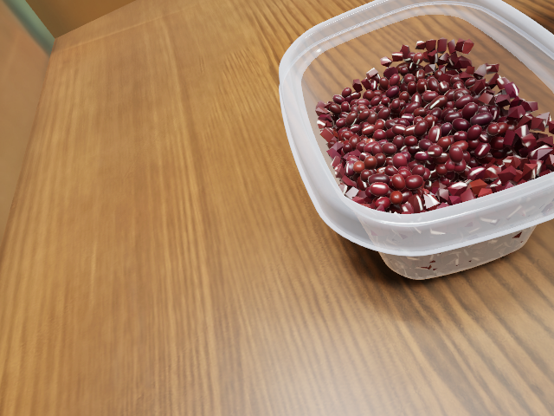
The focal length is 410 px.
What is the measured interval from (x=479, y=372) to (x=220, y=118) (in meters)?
0.26

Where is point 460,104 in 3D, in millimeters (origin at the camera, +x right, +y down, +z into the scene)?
(90, -51, 199)

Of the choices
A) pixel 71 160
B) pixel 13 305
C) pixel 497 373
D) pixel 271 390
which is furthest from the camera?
pixel 71 160

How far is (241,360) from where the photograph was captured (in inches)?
8.12

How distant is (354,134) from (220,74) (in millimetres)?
204

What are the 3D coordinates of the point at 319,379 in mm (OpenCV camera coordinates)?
(20, 79, 189)

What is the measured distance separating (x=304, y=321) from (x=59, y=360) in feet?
0.49

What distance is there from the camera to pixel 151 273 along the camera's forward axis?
0.857ft

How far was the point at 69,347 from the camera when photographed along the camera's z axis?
0.24 metres

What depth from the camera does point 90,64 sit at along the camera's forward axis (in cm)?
50.3

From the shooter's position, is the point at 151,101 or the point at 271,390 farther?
the point at 151,101

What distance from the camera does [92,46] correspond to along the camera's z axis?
21.21 inches

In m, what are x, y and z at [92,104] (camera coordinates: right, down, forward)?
(-0.197, -0.110, 0.434)

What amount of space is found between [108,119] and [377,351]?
0.34 metres

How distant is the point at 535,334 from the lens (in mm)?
173

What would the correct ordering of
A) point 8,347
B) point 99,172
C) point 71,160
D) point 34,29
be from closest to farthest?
point 8,347 < point 99,172 < point 71,160 < point 34,29

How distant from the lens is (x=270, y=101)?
336mm

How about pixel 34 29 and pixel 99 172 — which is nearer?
pixel 99 172

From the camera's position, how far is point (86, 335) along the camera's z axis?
0.809 ft

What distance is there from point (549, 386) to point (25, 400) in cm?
26.2

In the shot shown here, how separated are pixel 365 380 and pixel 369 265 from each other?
0.06 m

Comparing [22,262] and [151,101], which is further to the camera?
[151,101]

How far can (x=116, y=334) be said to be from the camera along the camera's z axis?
0.788 ft
